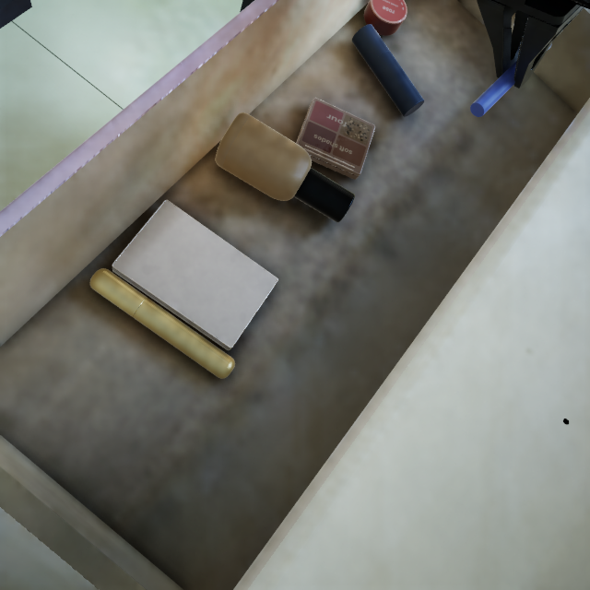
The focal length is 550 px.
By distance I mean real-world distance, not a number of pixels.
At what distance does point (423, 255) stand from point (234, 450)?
22.6 cm

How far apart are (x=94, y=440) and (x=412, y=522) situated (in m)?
0.216

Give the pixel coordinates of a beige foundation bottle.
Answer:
[270, 154]

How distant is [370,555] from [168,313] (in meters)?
0.208

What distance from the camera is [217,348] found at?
39.7 cm

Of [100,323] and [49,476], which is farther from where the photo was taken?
[100,323]

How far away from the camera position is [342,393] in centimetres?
42.8

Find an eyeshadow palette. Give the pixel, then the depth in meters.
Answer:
[333, 146], 0.464 meters

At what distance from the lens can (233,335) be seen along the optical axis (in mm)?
402

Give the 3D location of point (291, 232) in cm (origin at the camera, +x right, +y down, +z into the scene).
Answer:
(-0.3, -5.0, 44.8)

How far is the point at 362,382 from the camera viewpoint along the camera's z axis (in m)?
0.435

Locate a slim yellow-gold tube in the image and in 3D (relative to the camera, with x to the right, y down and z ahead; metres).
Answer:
(156, 316), at (-0.097, 0.015, 0.386)

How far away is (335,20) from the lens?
1.573 feet

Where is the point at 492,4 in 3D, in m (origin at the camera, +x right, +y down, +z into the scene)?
(0.129, -0.190, 0.362)

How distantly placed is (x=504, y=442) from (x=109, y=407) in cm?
25.6

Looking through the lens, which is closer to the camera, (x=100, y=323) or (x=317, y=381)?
(x=100, y=323)

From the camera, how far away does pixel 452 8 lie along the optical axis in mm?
550

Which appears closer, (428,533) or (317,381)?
(428,533)

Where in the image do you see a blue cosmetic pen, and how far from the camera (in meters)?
(478, 112), 0.406 meters

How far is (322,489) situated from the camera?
11.08 inches

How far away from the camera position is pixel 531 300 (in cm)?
33.9

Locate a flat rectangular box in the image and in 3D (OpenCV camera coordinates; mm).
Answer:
[194, 293], at (-73, -1, 402)
